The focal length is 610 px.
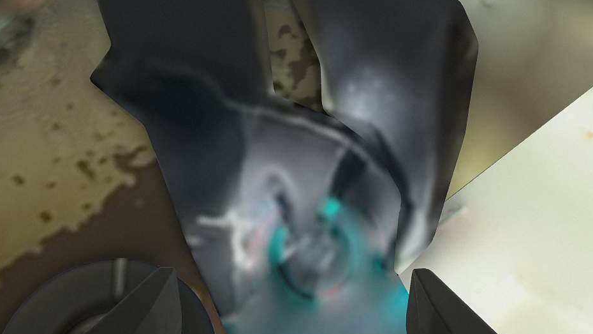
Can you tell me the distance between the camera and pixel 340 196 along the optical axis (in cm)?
16.7

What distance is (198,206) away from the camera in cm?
16.9

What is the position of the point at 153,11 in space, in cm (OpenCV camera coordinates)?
(-4.7, -5.1, 20.2)

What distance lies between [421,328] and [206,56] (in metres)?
0.12

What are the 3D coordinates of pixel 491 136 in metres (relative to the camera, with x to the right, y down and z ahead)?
(0.059, -0.009, 0.184)

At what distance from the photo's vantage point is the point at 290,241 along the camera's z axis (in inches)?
6.43

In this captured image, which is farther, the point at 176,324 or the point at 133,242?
the point at 133,242

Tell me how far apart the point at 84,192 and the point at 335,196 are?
72mm

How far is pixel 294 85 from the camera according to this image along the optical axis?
193mm

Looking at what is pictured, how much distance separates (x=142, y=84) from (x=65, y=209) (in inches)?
1.74

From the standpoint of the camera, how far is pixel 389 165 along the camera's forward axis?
0.559 ft

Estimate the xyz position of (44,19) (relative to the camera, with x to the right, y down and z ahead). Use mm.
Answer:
(-85, -50, 206)

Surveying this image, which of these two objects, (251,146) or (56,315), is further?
(251,146)

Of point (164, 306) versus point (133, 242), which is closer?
point (164, 306)

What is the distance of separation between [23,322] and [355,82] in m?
0.11

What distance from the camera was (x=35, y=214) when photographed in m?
0.17

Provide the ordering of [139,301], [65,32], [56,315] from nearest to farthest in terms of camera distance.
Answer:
[139,301], [56,315], [65,32]

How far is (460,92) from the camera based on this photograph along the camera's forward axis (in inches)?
6.87

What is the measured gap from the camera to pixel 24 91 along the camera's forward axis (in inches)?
7.56

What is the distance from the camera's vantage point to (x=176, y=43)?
0.641 feet

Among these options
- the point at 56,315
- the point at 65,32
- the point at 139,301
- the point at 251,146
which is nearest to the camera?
the point at 139,301

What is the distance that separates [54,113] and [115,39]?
31 millimetres

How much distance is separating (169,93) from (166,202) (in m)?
0.04
